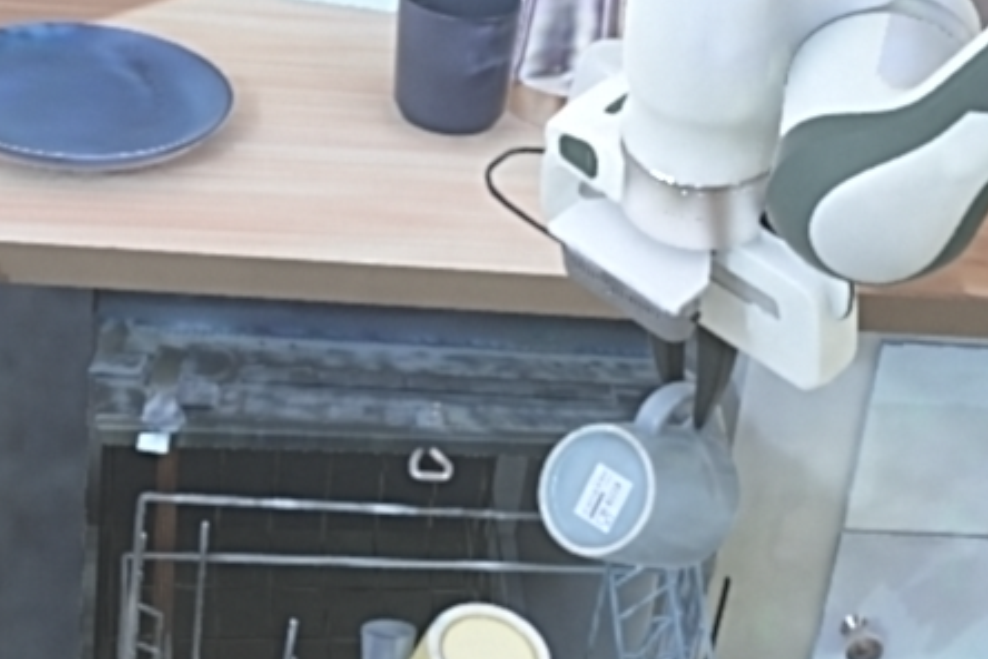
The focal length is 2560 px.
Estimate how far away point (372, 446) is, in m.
1.58
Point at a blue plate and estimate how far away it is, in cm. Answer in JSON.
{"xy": [16, 90], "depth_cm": 173.1}
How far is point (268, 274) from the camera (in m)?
1.60
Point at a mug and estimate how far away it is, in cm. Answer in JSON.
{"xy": [635, 468], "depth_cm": 143.3}
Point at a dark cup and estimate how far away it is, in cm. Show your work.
Location: (448, 32)
Opposite edges: (394, 46), (516, 59)
Apparent size = sqrt((516 - 394)**2 + (59 - 46)**2) = 123 px
Actual size ~ 8.4 cm
Depth = focal length * actual size / apparent size = 2560 * 8.4 / 123 = 174.8 cm
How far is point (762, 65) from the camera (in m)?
1.25
